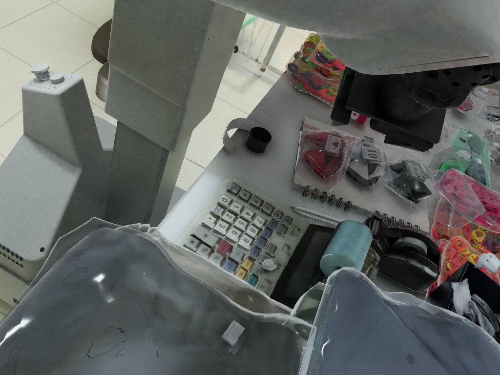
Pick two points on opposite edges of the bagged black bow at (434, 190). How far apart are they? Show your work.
True size ≈ 15.1 cm
Edges: (390, 161), (476, 217)
Size in the image = sqrt((476 - 390)^2 + (217 - 161)^2) = 103 px
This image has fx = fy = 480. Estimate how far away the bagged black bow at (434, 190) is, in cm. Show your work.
Depth = focal length * true size / size in the image = 480 * 15.1 / 103 = 70.4 cm
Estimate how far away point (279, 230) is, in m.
0.564
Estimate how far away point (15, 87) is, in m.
1.856
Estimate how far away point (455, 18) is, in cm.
23.7
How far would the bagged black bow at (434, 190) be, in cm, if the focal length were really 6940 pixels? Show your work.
Depth = focal length * true size / size in the image = 6940 * 15.1 / 103 = 1017.4 cm
